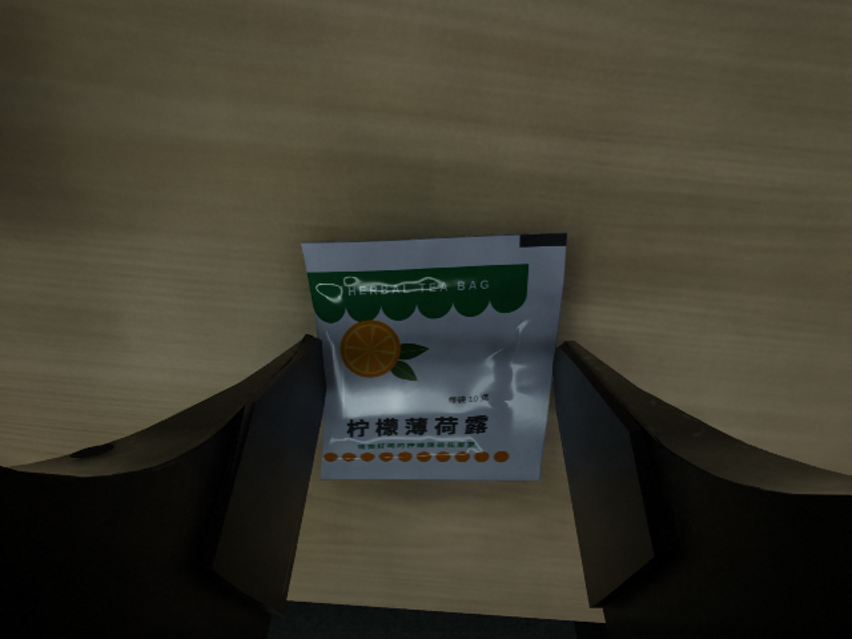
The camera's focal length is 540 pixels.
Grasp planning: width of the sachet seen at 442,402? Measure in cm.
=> Somewhere near 6.4 centimeters.
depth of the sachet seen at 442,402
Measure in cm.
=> Estimated at 15.5 centimeters.
